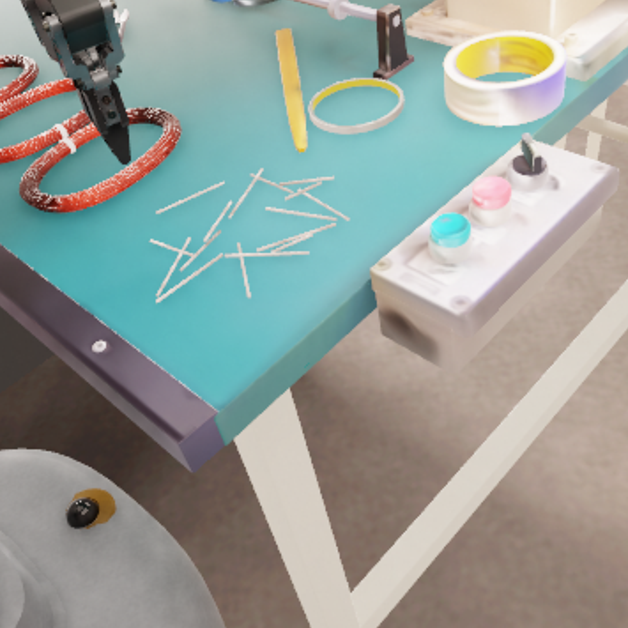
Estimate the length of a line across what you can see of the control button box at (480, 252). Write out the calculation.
Real size ≈ 18.5 cm
Edges: (394, 342), (576, 154)
Apparent size = √((576 - 394)² + (342 - 154)²) = 262 px
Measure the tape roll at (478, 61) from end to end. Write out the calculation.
Real size ≈ 9.5 cm
Edges: (444, 78), (566, 78)
Apparent size = 566 - 444 = 122 px
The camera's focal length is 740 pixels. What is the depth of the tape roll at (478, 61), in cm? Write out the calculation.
Distance = focal length · real size / apparent size = 740 · 9.5 / 122 = 57.6 cm
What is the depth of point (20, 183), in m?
0.611
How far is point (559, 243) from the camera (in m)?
0.475
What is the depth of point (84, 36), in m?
0.425
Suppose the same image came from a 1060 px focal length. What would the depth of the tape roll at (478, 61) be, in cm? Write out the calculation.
Distance = focal length · real size / apparent size = 1060 · 9.5 / 122 = 82.5 cm
